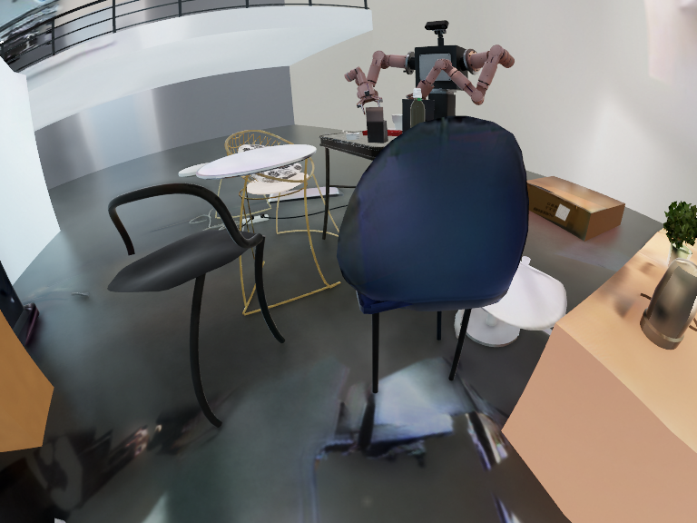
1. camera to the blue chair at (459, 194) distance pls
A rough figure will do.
54cm.
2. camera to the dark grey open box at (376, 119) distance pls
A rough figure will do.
125cm.
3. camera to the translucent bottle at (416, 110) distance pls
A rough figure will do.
119cm.
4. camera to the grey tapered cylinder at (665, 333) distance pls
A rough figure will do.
41cm.
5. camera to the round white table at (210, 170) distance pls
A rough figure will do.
110cm.
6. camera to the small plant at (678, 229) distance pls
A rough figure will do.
59cm.
